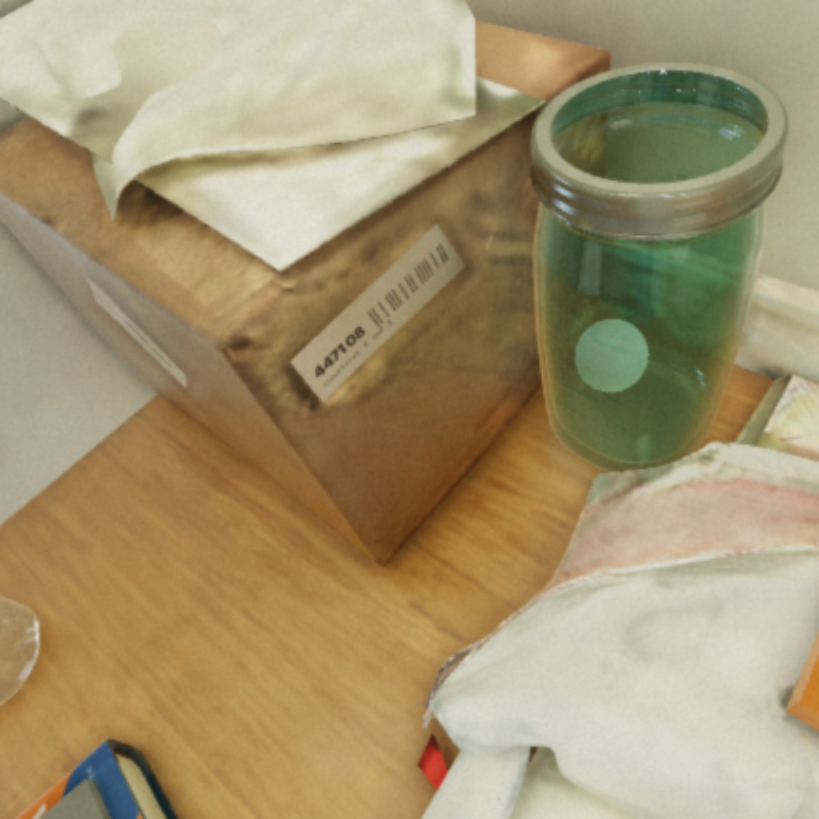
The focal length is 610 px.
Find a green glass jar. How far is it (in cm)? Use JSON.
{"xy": [677, 268], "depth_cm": 21.3}
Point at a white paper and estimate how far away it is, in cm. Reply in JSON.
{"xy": [261, 196], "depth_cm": 20.5}
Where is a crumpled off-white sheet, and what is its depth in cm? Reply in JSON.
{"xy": [344, 42], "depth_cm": 24.3}
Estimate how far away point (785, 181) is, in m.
0.282
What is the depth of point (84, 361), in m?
0.365
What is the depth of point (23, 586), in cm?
34.1
